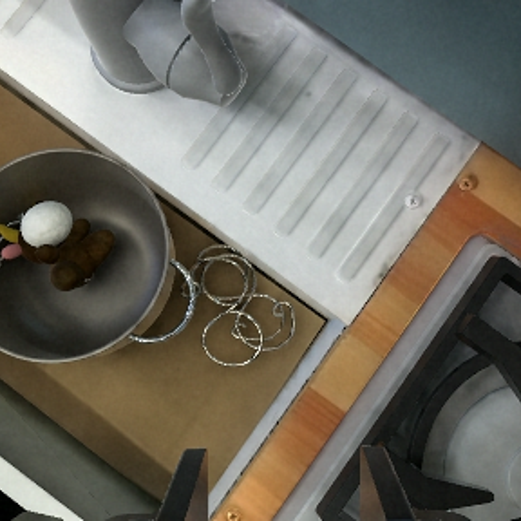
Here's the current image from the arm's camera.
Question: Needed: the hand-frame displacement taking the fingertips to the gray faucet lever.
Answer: The gripper-frame move from the fingertips to the gray faucet lever is 2.8 cm left, 12.7 cm up and 6.0 cm forward.

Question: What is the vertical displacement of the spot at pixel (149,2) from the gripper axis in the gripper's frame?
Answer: In the eye-in-hand camera, the up/down gap between the gripper's aim and the spot at pixel (149,2) is 15.1 cm up.

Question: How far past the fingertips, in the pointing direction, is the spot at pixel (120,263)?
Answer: Along where the gripper points, the separation between its tips and the spot at pixel (120,263) is 21.8 cm.

